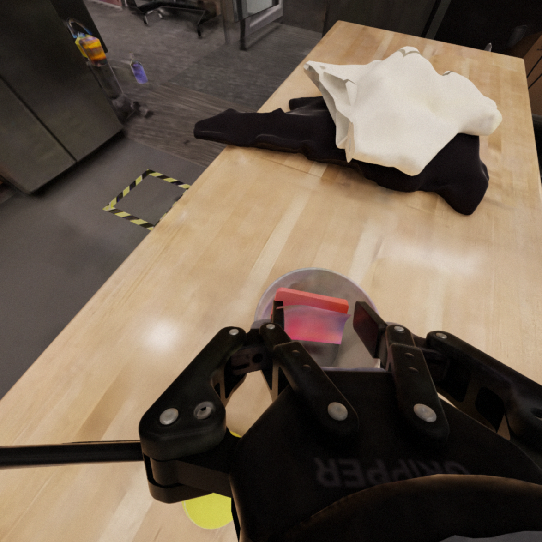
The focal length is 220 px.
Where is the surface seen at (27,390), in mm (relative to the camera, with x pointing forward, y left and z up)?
(262, 273, -134)

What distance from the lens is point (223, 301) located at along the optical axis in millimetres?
305

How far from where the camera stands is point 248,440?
6.2 cm

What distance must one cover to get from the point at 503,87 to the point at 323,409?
0.95 meters

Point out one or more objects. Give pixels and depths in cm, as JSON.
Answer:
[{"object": "white cloth", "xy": [404, 92], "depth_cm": 32.5}, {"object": "pink sticky notes", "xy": [311, 325], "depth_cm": 17.6}]

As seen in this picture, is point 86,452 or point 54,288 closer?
point 86,452

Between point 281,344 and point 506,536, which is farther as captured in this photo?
point 281,344

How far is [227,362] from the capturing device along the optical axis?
0.11 m

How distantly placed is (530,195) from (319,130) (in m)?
0.41

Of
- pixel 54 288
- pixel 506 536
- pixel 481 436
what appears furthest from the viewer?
pixel 54 288

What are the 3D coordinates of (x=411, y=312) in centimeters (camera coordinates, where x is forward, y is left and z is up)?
(29.5, -19.3, -5.6)

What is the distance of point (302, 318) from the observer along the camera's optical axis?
0.17 metres

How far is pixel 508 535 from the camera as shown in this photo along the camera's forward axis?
0.068 feet

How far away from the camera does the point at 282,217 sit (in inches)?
14.48

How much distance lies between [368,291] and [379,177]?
22.0cm

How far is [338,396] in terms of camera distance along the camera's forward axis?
0.07m

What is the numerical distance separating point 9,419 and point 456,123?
718mm

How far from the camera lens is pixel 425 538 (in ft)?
0.09
